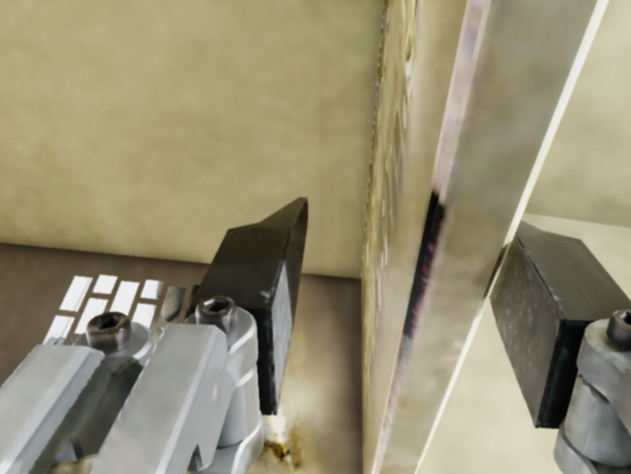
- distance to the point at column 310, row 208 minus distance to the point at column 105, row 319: 23.3 centimeters
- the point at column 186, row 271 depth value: 35.4 centimeters
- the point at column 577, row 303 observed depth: 7.8 centimeters
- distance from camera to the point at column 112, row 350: 6.7 centimeters
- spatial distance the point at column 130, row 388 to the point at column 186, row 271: 29.4 centimeters
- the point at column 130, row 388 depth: 6.7 centimeters
